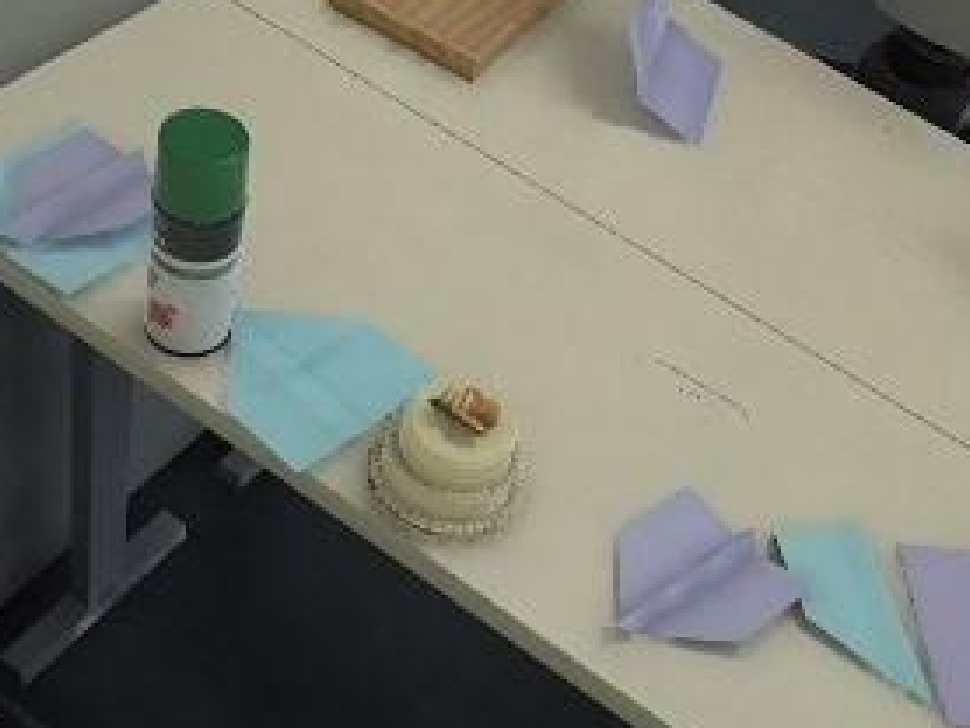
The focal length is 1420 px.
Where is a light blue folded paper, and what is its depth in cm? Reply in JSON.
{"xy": [292, 358], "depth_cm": 102.6}
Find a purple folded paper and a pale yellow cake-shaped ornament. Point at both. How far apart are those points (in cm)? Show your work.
Purple folded paper: at (78, 180), depth ≈ 109.5 cm
Pale yellow cake-shaped ornament: at (460, 442), depth ≈ 92.8 cm
Offset in the image plane ≈ 35.6 cm
Depth offset = 109.5 − 92.8 = 16.7 cm
Straight-line distance = √(offset in the image plane² + depth offset²) = √(35.6² + 16.7²) = 39.3 cm
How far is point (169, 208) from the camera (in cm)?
91.0
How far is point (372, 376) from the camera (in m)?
1.03
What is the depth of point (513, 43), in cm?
135.1
